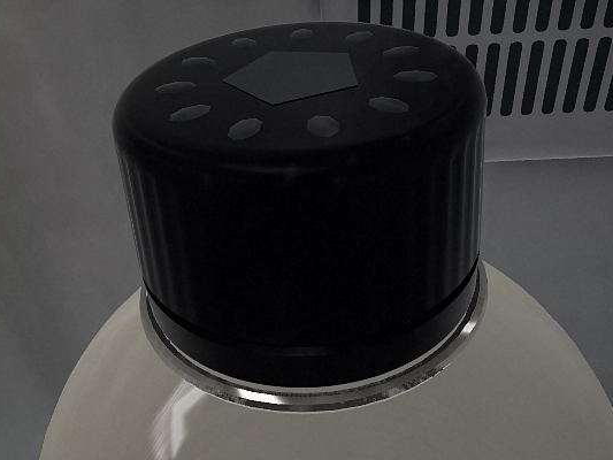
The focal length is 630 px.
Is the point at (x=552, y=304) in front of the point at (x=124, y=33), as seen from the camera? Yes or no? no
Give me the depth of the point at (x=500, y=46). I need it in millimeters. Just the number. 173
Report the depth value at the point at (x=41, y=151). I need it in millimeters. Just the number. 202
